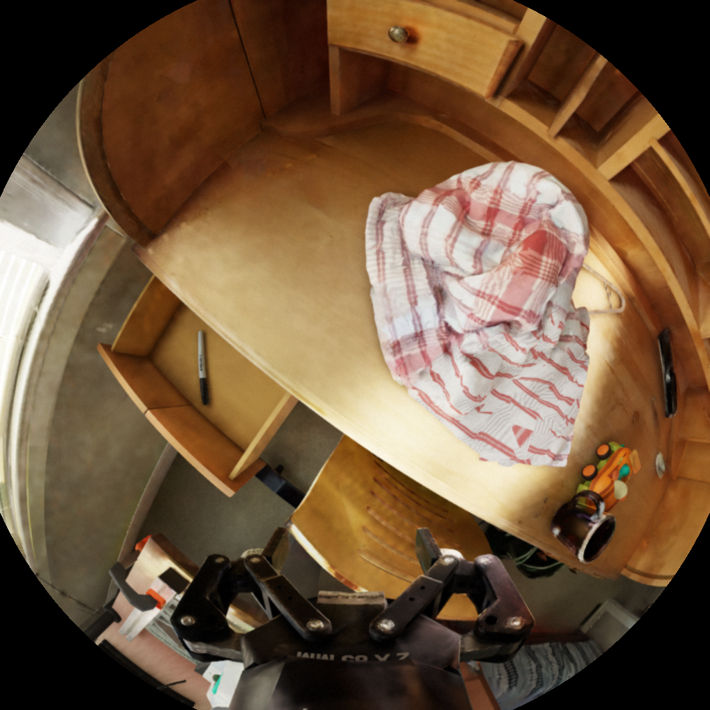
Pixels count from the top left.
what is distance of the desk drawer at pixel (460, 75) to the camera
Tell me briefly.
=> It's 0.143 m away.
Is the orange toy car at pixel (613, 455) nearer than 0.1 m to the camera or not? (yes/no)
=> No.
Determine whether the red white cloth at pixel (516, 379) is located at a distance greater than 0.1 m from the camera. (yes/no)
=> Yes.
